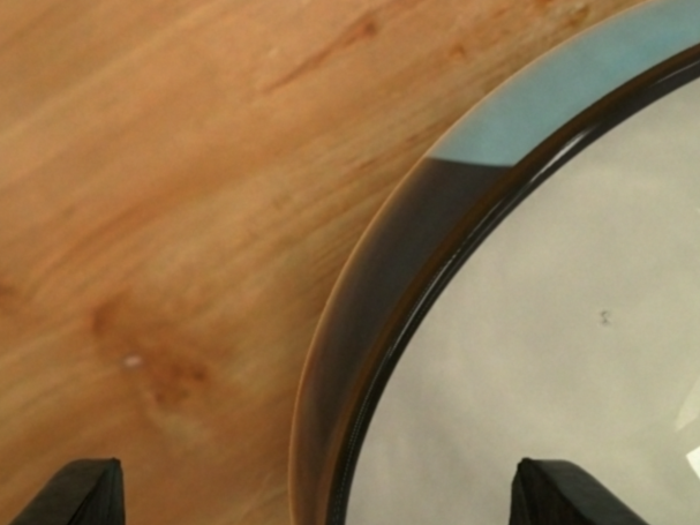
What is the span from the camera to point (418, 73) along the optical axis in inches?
5.20

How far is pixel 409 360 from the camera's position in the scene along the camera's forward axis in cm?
13.0

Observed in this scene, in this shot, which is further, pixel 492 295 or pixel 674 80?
pixel 492 295

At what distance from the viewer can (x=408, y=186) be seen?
0.084 meters

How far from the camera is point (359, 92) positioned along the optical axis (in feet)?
0.430

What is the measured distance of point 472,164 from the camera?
79 mm

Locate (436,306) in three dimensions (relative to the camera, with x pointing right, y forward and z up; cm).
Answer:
(1.4, 13.0, -0.7)

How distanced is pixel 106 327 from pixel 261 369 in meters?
0.029

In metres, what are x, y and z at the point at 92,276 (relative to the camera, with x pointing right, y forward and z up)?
(-0.044, 0.133, -0.002)

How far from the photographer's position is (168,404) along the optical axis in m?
0.145

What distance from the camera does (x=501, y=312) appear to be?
5.35 inches

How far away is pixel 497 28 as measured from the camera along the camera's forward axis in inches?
5.20

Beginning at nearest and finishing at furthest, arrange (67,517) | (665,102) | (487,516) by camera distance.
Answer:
(67,517) < (665,102) < (487,516)

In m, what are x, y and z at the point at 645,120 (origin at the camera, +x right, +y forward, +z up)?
(0.044, 0.123, 0.021)

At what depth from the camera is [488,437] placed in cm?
14.3

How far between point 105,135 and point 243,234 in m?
0.028

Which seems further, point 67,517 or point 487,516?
point 487,516

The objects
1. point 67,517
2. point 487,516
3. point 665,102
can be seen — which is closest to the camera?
point 67,517

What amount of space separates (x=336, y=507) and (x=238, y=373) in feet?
0.218

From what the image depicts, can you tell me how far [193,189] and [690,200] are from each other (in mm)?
81

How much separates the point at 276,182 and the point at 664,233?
0.212ft

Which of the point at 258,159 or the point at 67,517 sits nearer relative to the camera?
the point at 67,517
